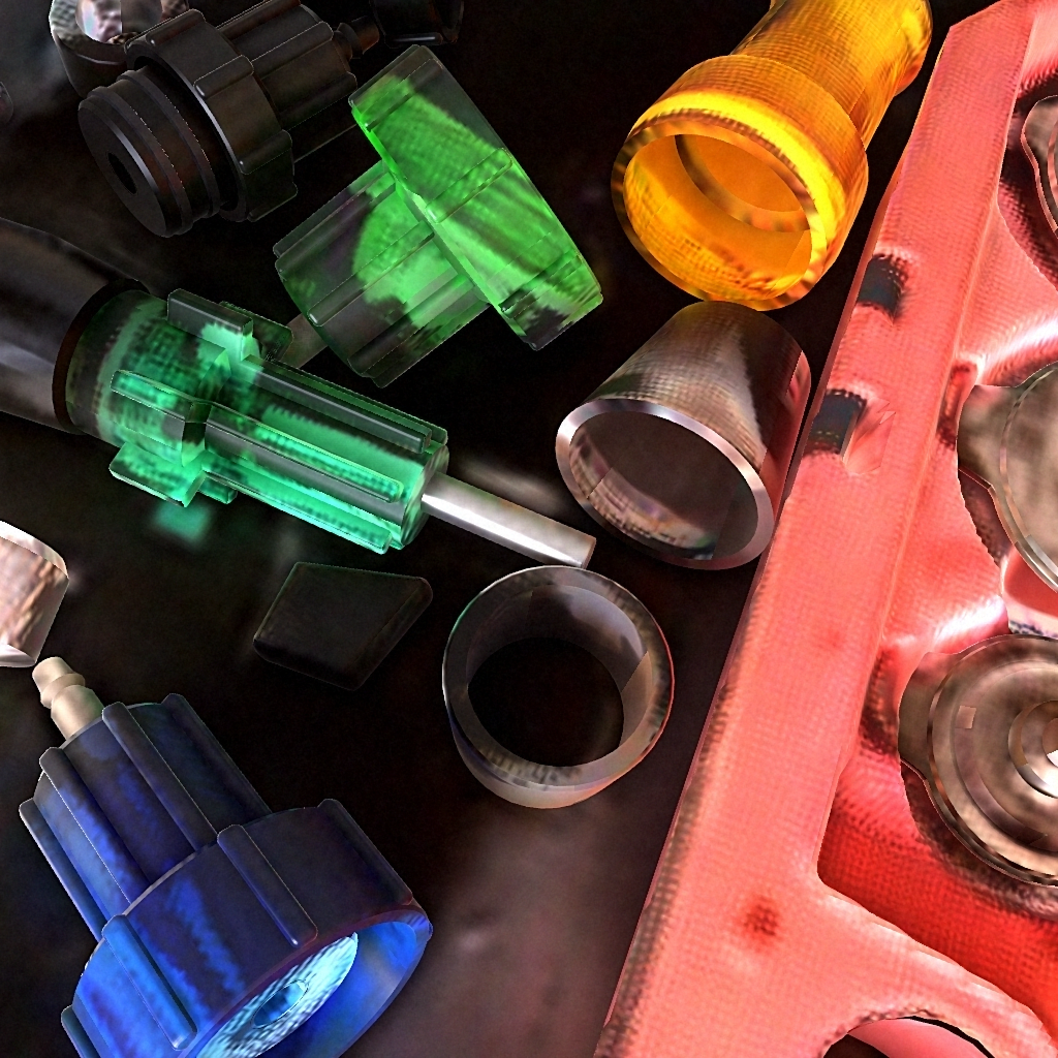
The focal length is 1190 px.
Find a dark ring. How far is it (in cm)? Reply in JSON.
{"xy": [628, 657], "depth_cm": 21.9}
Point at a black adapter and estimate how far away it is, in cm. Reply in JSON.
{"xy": [207, 149], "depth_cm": 23.9}
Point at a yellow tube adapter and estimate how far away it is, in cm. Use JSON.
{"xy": [809, 81], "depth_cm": 23.4}
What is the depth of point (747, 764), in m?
0.177
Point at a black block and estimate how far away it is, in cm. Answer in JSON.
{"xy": [310, 616], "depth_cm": 22.1}
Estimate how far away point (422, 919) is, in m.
0.185
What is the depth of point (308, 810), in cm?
18.2
